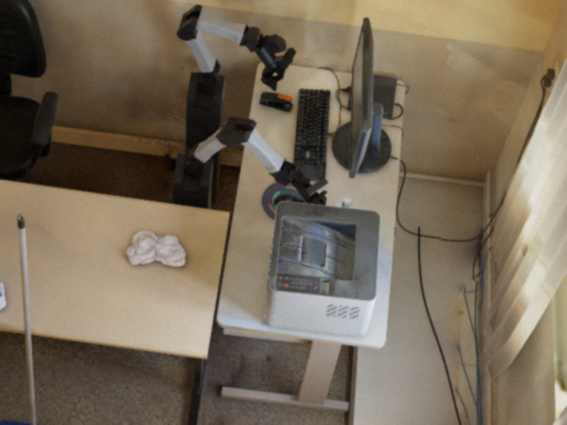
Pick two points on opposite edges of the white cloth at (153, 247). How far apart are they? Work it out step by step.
Real size ≈ 19.8 cm
Endpoints: (129, 247), (183, 249)
Size in the image = sqrt((183 - 129)^2 + (249 - 247)^2) = 54 px
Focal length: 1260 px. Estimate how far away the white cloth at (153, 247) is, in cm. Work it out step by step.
Depth = focal length * real size / size in the image = 1260 * 19.8 / 54 = 462.0 cm
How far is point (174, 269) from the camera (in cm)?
463.8
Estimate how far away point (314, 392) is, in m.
5.087
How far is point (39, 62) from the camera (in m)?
5.132
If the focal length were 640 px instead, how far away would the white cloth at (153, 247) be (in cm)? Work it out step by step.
Depth = focal length * real size / size in the image = 640 * 19.8 / 54 = 234.7 cm
